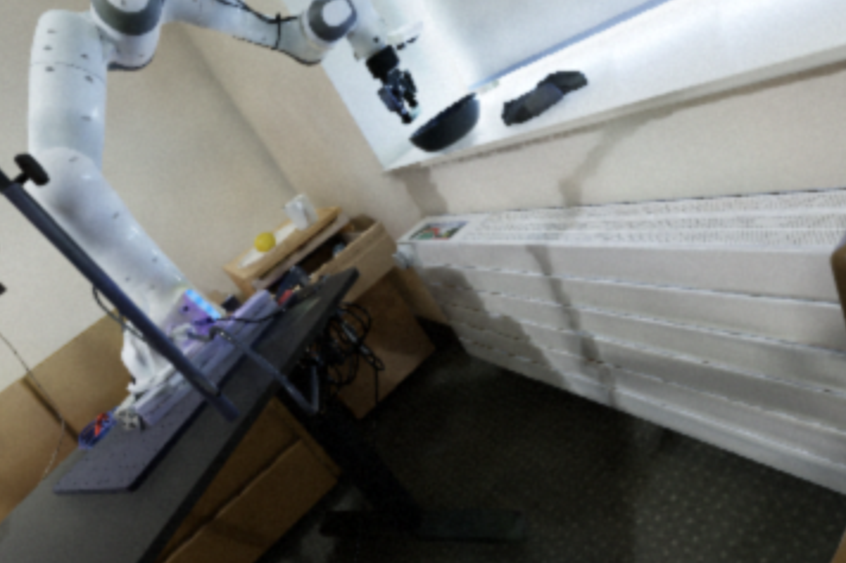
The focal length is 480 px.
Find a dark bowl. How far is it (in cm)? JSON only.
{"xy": [433, 131], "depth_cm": 106.9}
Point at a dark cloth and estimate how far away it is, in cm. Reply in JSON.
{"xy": [557, 86], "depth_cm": 90.3}
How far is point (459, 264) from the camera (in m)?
1.157
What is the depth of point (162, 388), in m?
0.804
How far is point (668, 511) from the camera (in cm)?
97.5
